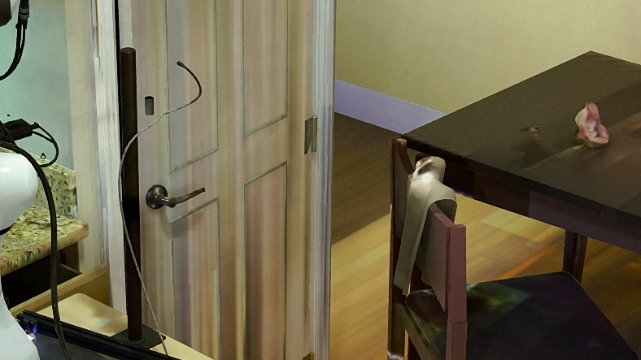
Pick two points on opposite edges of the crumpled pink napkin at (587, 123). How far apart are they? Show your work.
Physical size ≈ 9.9 cm
Opposite edges: (581, 110), (597, 146)
Size in pixels = sqrt((597 - 581)^2 + (146 - 110)^2) = 39 px
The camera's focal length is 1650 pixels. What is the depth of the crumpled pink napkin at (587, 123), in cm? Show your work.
Depth = focal length * physical size / size in pixels = 1650 * 9.9 / 39 = 418.8 cm
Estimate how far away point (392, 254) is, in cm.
382.7
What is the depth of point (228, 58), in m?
3.56
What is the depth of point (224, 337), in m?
3.83
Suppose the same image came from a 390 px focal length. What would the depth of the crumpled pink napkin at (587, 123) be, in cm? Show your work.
Depth = focal length * physical size / size in pixels = 390 * 9.9 / 39 = 99.0 cm
